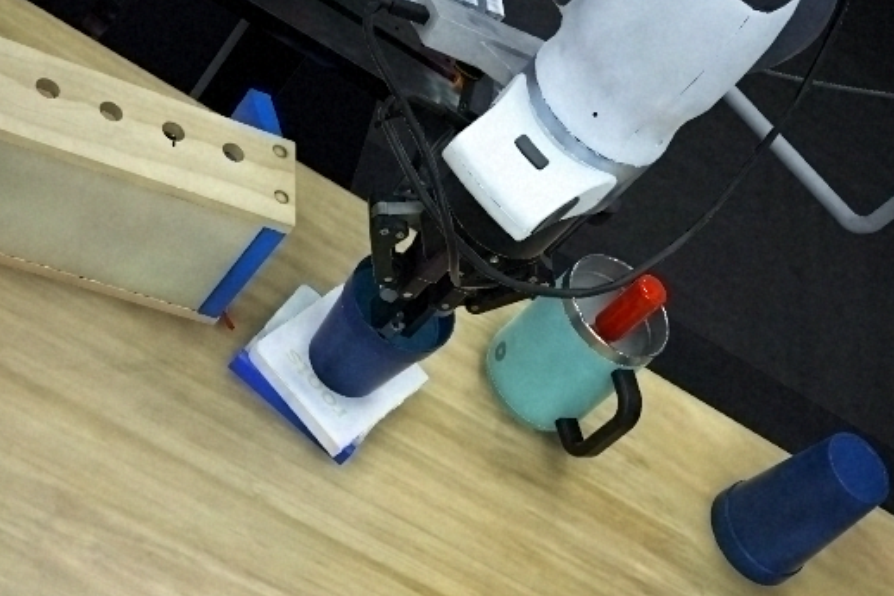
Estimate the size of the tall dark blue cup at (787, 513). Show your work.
Real size ≈ 13.6 cm
Endpoints: (725, 555), (876, 454)
Size in the image = √((876 − 725)² + (555 − 454)²) = 182 px
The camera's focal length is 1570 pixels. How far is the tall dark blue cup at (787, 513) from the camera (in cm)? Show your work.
Depth = focal length × real size / size in the image = 1570 × 13.6 / 182 = 117.3 cm
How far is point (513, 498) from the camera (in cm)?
111.9
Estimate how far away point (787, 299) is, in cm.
286.6
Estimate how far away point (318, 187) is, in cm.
117.9
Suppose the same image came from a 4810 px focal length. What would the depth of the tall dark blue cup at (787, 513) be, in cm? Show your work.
Depth = focal length × real size / size in the image = 4810 × 13.6 / 182 = 359.4 cm
